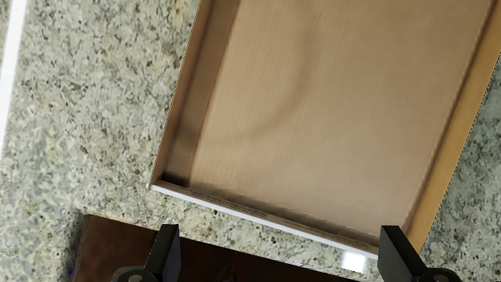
Q1. The point at (61, 209), left of the hand or right of it? Use a full sentence.
A1. For alignment with the point at (61, 209), the direction of travel is left.

Q2. What left/right and up/down correction puts the point at (70, 78) dead ahead of the jaws? No need to be exact. Use a full sentence.
A2. The alignment correction needed for the point at (70, 78) in the end effector's frame is 23 centimetres left and 2 centimetres up.

Q3. Does the point at (498, 120) lie on the left-hand or right-hand side of the gripper? Use a full sentence.
A3. In this image, the point at (498, 120) sits on the gripper's right.

Q4. Robot self-check: advance 70 centimetres in gripper direction; still short of the point at (61, 209)?
A4. no

Q5. How far ahead of your fingertips is the point at (70, 78), counting only the way the gripper faces? No need to be exact. Use a full sentence.
A5. The along-axis distance from the fingertips to the point at (70, 78) works out to 34 centimetres.

Q6. Estimate how much forward motion is left before the fingertips draw even with the point at (498, 120). No need to be exact. Use a full sentence.
A6. The point at (498, 120) lies ahead of the gripper tips, along the gripper axis, by 32 centimetres.

